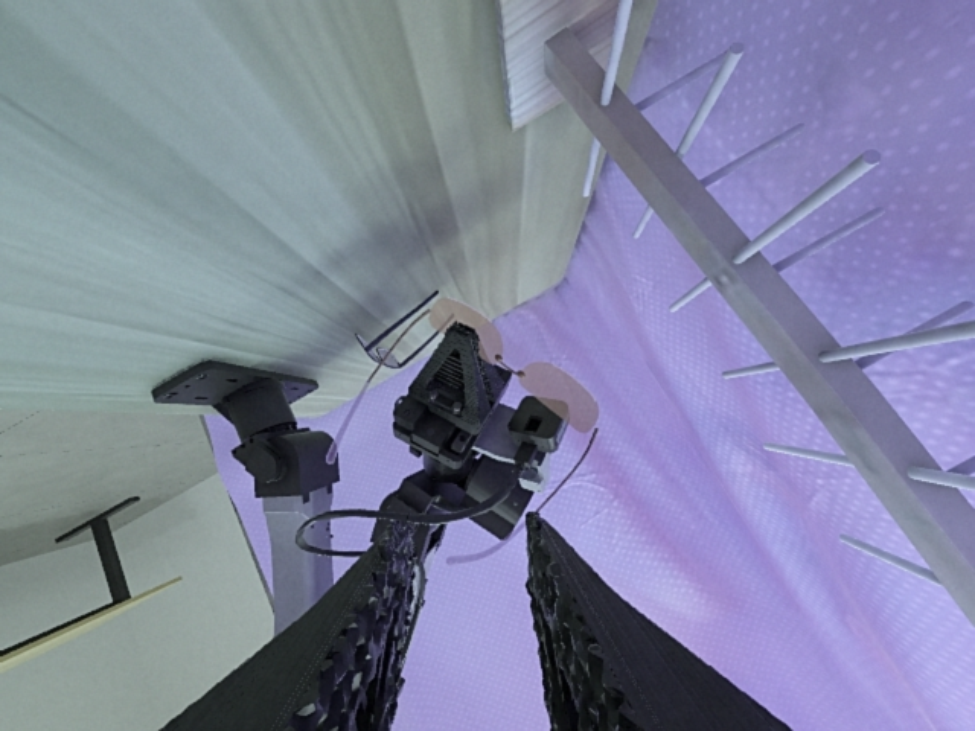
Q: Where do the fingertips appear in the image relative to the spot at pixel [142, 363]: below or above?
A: below
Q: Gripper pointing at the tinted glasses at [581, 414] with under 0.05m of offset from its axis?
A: nope
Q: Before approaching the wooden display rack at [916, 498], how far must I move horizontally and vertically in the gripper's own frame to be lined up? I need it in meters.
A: right by 0.204m / down by 0.040m
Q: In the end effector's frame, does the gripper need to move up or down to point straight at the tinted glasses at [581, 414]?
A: down
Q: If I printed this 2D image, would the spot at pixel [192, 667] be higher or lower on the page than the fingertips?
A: lower
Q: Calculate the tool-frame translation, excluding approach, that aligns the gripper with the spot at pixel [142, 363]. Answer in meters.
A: left by 0.294m / down by 0.032m
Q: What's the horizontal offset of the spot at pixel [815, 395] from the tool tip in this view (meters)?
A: right by 0.181m
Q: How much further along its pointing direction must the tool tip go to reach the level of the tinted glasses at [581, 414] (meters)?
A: about 0.135m
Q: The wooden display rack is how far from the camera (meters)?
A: about 0.163m
